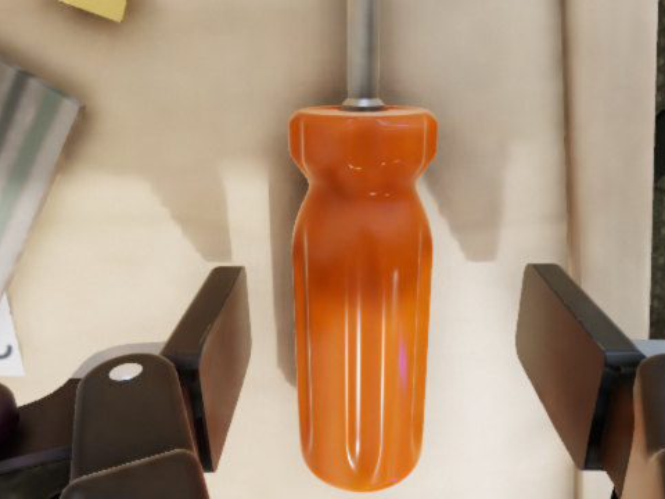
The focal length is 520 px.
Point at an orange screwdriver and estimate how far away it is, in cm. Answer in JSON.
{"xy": [340, 404], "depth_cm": 10.8}
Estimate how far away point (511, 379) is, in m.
0.14
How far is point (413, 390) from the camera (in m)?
0.12
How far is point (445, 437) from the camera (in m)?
0.15
